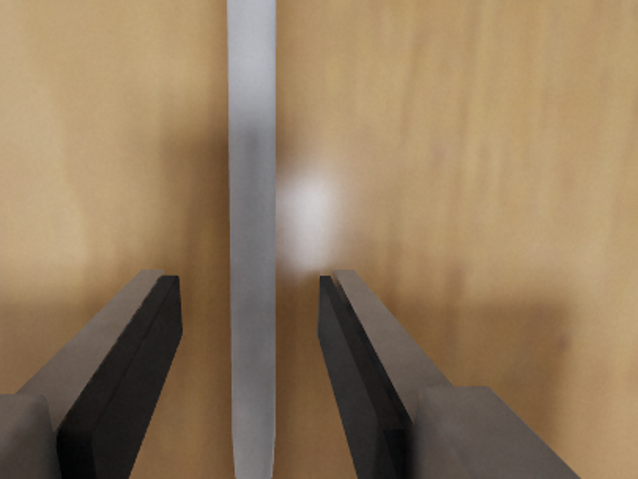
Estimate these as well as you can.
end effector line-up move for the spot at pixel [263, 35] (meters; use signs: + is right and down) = +0.004, -0.048
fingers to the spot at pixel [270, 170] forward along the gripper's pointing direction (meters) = 0.008
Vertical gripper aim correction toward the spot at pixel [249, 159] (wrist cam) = up
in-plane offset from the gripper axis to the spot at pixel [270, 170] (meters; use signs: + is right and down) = +0.004, -0.024
